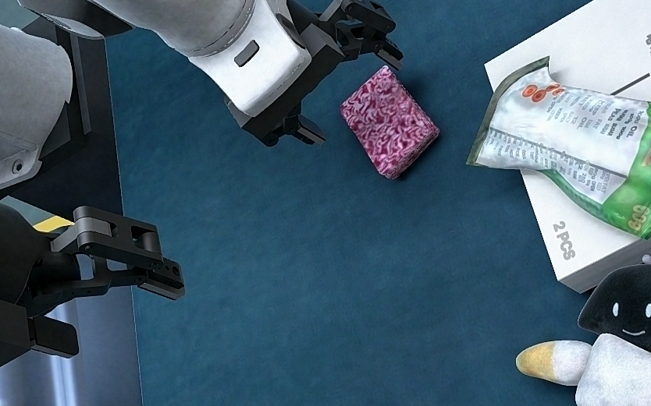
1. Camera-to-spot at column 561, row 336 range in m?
1.09
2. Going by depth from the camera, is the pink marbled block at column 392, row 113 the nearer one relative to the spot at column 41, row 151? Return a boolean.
True
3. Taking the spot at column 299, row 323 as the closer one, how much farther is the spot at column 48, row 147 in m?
0.23
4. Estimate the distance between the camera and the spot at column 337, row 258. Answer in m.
1.24
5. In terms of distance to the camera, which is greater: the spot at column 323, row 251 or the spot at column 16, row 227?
spot at column 323, row 251
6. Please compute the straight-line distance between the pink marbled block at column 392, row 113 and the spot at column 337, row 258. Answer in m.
0.13
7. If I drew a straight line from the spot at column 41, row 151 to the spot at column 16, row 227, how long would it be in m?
0.68
